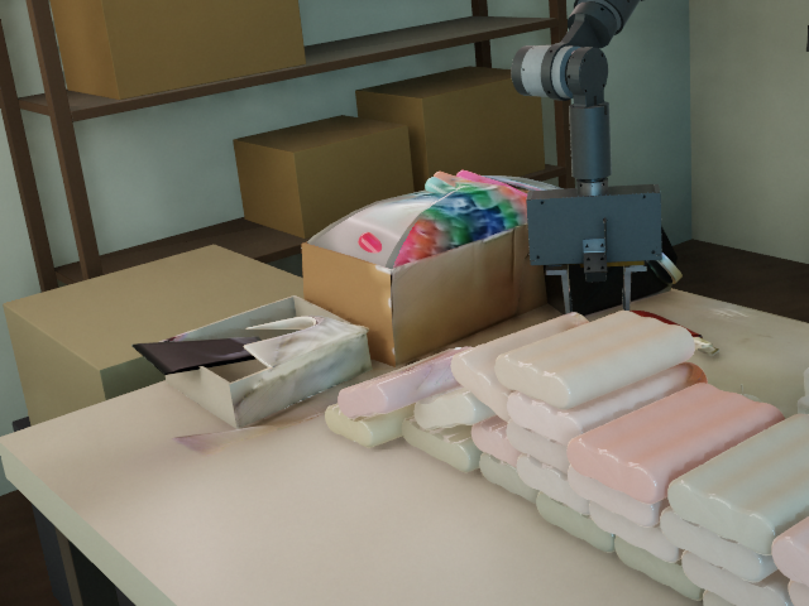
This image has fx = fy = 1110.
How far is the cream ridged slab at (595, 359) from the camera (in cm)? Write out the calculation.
Physical size ≈ 17.5 cm
Opposite edges: (511, 390), (683, 327)
Apparent size = √((683 - 511)² + (390 - 327)²) = 183 px
Depth = focal length · physical size / apparent size = 1110 · 17.5 / 183 = 106.1 cm
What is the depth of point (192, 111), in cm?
289.2
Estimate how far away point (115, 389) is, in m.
1.749
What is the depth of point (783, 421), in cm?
92.8
